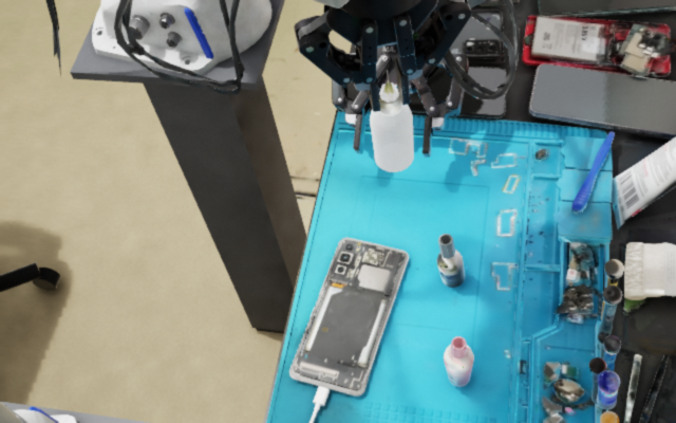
> How far is the surface at [458, 414] from where the picture was taken?
It's roughly 771 millimetres from the lens.
> What distance is the smartphone at [650, 103] from the camera at?
The camera is 931 millimetres from the smartphone at [650, 103].
> What's the camera depth reading for the red open phone at [616, 38]?
Its depth is about 988 millimetres.
> Quick one: depth of the surface at [334, 394]?
It's roughly 795 millimetres from the lens.
> The red open phone at [616, 38] from the translucent dropper bottle at [385, 139], distance?
I get 394 millimetres.
> Distance between the smartphone at [650, 103] and the surface at [458, 414] please
Just about 407 millimetres.
